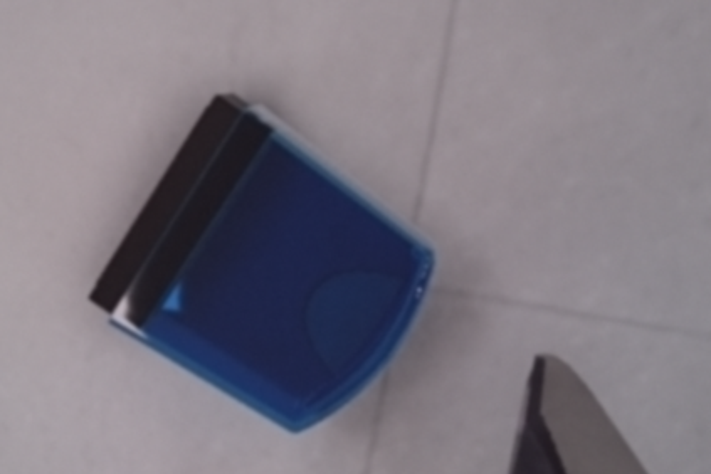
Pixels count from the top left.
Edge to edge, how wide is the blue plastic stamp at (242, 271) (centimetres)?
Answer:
5.4
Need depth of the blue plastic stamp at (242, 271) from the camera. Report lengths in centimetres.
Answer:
16.1
